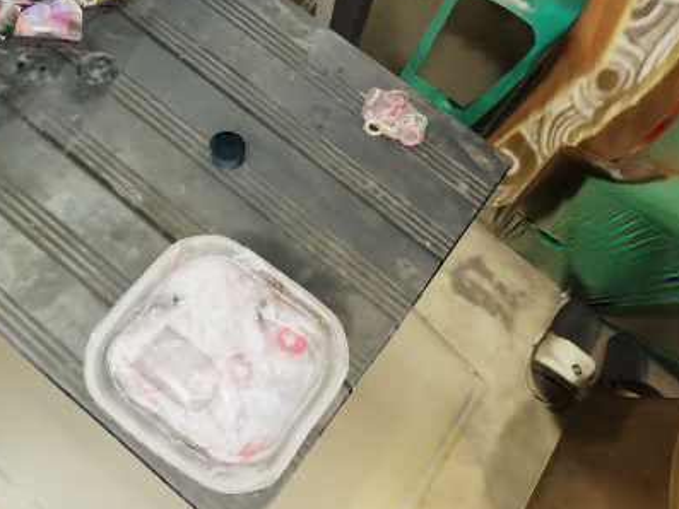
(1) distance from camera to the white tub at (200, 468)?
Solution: about 19.5 centimetres
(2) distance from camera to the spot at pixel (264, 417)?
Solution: about 21.8 centimetres
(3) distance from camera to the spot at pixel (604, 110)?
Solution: about 65.3 centimetres
